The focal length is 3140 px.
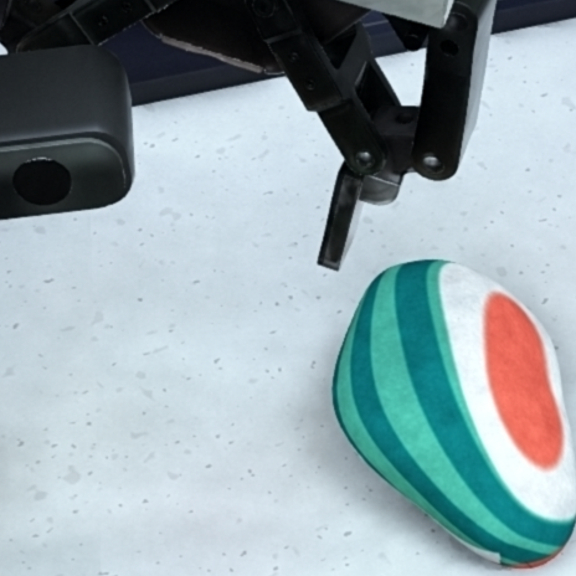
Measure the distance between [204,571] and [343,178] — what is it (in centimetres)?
20.7

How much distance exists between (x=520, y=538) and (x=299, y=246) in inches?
6.94

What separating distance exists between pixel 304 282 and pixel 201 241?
4.5cm

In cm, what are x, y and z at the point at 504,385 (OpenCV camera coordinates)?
(7.3, 3.3, 105.2)

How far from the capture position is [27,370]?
3.685 feet

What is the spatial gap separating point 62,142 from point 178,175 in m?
0.403

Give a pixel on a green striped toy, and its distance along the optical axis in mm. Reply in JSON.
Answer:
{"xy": [435, 380], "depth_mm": 1048}

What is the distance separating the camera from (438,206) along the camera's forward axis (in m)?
1.170

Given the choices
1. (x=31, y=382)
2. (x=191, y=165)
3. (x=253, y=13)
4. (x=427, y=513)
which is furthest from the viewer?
(x=191, y=165)

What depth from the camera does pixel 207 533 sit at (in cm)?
106.3

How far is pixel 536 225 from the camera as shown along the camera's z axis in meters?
1.160

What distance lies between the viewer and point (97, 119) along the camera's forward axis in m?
0.790

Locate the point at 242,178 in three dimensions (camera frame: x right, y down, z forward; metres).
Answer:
(-0.017, -0.042, 1.188)

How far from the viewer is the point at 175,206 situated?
1179mm

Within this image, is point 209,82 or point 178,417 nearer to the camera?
point 178,417

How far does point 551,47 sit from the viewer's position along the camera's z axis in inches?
48.44

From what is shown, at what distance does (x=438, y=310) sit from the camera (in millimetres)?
1065

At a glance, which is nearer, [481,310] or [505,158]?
[481,310]
